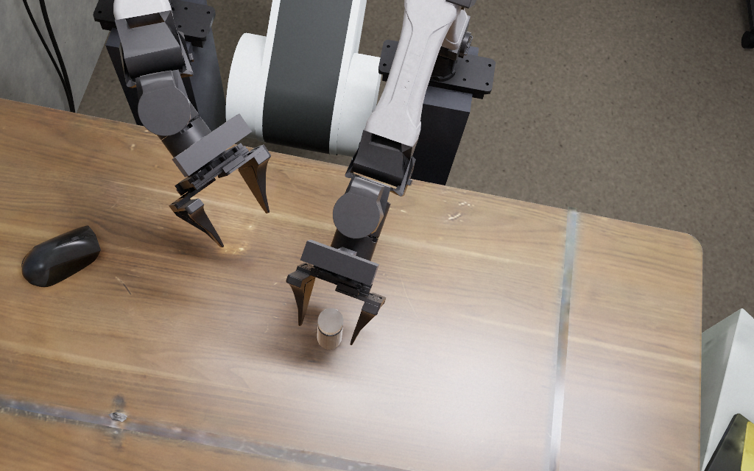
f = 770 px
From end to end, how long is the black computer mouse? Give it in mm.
I'd guess 118 mm.
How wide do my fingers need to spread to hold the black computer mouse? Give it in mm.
I'd estimate 63 mm.
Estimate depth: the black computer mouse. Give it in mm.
Approximately 1134 mm.
